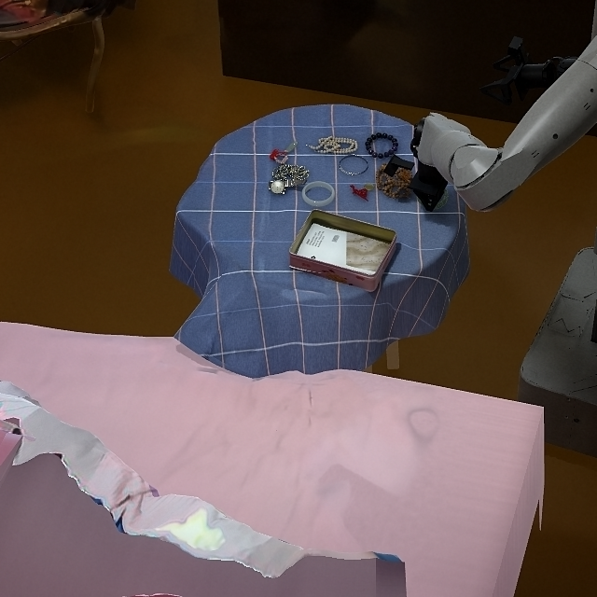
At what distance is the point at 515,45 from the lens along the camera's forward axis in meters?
4.835

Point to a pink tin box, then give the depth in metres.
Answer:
[325, 217], 4.610 metres

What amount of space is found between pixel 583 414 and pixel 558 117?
1.087 meters

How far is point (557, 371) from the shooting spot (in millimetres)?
4896

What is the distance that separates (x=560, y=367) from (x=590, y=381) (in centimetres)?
8.0

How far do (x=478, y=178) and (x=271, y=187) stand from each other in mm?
797

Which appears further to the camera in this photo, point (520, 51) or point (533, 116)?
point (520, 51)

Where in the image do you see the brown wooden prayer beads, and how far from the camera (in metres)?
(402, 174), 4.715 metres

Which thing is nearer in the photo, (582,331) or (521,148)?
(521,148)

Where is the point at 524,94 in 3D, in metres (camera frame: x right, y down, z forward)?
(0.533, -0.481, 4.896)

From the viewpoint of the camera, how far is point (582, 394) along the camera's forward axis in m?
4.848

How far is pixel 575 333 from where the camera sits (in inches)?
196.13

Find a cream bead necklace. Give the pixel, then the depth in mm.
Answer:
(348, 150), 4797 mm

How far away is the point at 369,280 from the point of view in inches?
175.98

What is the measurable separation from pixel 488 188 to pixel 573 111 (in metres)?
0.220

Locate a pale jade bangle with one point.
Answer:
(328, 200)

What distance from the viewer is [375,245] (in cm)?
458.3

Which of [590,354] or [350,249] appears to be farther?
[590,354]

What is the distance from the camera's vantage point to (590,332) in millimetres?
4987

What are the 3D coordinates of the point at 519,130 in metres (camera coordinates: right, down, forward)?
(0.426, -0.325, 4.010)

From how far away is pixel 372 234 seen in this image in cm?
458.9
